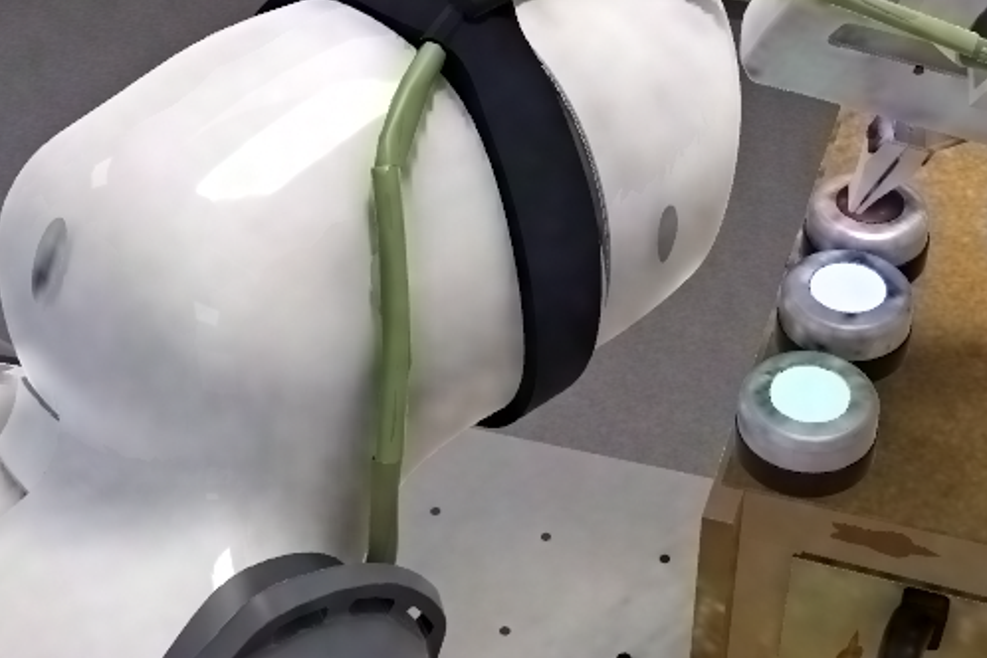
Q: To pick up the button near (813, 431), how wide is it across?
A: 6.8 centimeters
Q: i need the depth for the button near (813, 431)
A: 75.6 centimeters
